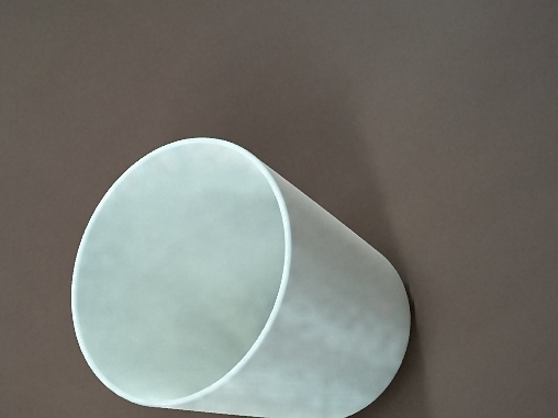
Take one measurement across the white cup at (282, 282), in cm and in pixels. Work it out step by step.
Real span ≈ 9.9 cm
Endpoints: (75, 262), (406, 294)
Span in pixels = sqrt((406 - 75)^2 + (294 - 262)^2) = 333 px
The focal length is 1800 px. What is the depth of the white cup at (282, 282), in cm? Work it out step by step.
Distance from the camera = focal length * real span / span in pixels = 1800 * 9.9 / 333 = 53.5 cm
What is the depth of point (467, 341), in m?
0.534
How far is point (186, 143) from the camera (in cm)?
51.1
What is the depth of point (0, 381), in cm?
64.7
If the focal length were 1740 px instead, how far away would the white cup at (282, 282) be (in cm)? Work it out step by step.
Distance from the camera = focal length * real span / span in pixels = 1740 * 9.9 / 333 = 51.7 cm
